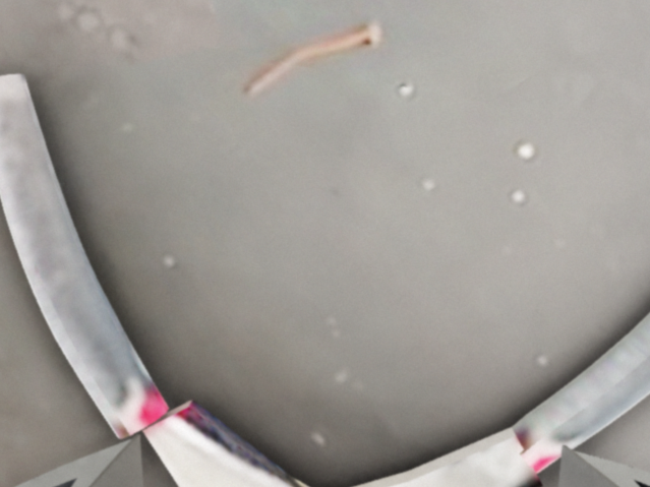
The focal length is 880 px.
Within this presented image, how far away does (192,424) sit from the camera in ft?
0.587

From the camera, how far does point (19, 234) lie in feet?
0.566

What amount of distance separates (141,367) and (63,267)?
0.083 ft

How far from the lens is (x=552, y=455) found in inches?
6.94

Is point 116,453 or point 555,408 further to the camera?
point 555,408

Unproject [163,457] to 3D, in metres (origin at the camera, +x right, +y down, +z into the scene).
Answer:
(-0.033, 0.043, 0.181)

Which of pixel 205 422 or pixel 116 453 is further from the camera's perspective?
pixel 205 422

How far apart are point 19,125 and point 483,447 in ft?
0.364

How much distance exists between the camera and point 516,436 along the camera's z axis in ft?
0.576

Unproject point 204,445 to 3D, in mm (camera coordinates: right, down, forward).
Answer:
(-24, 41, 180)

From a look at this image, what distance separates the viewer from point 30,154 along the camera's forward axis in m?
0.171

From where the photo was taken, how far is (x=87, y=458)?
0.155 meters

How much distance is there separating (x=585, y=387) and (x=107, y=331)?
0.095 meters

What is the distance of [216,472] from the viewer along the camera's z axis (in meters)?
0.180

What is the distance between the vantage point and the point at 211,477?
18.1cm

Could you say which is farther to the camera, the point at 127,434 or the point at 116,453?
the point at 127,434
